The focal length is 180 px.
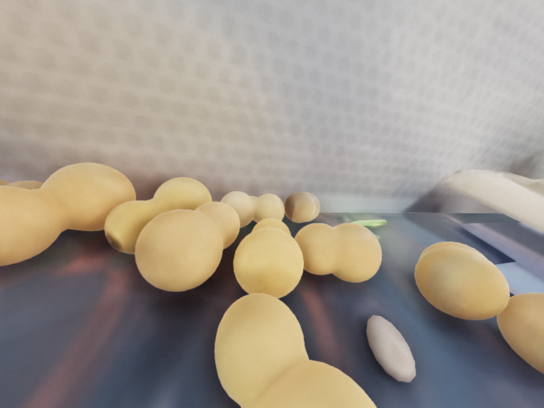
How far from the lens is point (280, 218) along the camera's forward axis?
0.367 feet

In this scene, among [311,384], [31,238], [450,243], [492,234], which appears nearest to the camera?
[311,384]

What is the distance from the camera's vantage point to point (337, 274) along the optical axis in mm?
84

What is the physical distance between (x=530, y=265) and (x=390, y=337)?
0.143m

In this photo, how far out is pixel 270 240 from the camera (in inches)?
2.57

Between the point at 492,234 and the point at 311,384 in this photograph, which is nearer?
the point at 311,384

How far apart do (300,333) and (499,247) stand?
0.188 m

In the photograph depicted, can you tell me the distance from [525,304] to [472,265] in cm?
2.0

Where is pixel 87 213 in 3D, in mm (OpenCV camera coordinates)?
(-76, 4, 76)

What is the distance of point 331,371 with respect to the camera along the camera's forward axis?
0.121 ft

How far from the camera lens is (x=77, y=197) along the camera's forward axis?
7.4 cm

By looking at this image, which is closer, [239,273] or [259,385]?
[259,385]

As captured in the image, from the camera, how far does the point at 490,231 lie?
0.549 feet

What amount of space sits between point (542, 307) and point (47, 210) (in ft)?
0.589

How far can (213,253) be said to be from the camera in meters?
0.065

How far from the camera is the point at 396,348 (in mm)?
63

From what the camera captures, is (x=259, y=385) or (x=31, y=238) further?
(x=31, y=238)

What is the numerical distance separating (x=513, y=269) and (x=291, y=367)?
0.165 metres

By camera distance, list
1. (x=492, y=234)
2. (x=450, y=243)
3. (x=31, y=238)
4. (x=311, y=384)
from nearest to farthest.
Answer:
1. (x=311, y=384)
2. (x=31, y=238)
3. (x=450, y=243)
4. (x=492, y=234)

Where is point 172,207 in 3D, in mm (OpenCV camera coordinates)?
(-46, 1, 85)

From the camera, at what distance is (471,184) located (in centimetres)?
16.9

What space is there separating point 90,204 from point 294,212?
9.6 cm

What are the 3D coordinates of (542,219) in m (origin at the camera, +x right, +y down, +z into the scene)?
(0.196, 0.012, 0.133)
